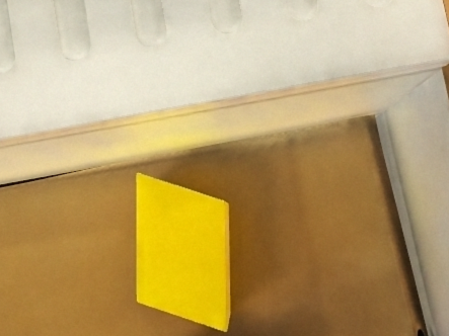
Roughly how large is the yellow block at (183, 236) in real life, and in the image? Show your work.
Actual size ≈ 3.9 cm
Edge pixels: (183, 187), (183, 317)
Apparent size = 317 - 187 = 130 px
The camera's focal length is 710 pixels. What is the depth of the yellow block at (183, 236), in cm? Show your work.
Distance = focal length * actual size / apparent size = 710 * 3.9 / 130 = 21.3 cm
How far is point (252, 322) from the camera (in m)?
0.246
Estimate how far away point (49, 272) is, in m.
0.254
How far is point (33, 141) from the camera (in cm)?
17.8
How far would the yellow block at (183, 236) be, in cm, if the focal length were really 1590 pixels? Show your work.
Distance = focal length * actual size / apparent size = 1590 * 3.9 / 130 = 47.7 cm
